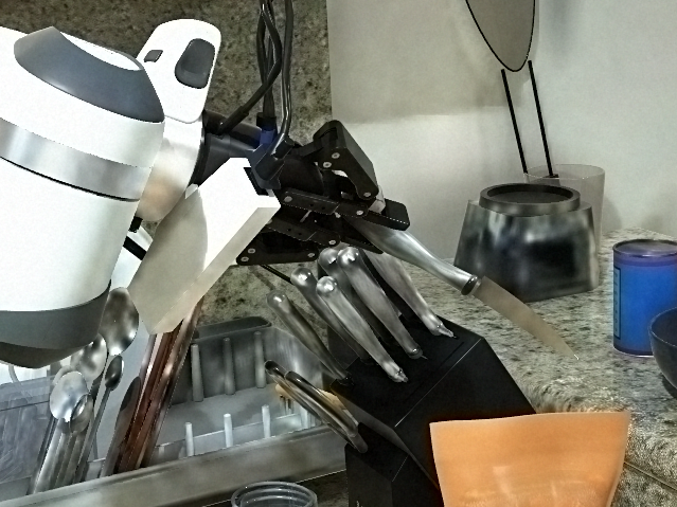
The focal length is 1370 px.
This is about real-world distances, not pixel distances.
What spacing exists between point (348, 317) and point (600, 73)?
0.900 metres

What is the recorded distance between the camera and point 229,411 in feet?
5.209

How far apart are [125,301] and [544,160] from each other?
32.51 inches

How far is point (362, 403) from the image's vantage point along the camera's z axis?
1.195 m

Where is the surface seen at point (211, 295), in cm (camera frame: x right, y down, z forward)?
(-15.8, 5.3, 170.5)

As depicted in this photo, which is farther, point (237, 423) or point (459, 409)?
point (237, 423)

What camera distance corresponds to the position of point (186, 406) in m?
1.609

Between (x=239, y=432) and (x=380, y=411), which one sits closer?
(x=380, y=411)

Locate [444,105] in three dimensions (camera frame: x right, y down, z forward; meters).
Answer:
(0.141, -0.197, 1.819)

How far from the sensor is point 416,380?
1.172 meters

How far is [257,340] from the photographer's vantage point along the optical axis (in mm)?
1645

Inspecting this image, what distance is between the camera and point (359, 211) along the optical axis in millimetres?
944

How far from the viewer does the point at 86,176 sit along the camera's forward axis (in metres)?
0.729

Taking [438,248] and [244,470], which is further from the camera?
[438,248]

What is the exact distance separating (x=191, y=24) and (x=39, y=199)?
0.627ft

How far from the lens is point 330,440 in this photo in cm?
133.7

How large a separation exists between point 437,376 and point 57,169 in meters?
0.515
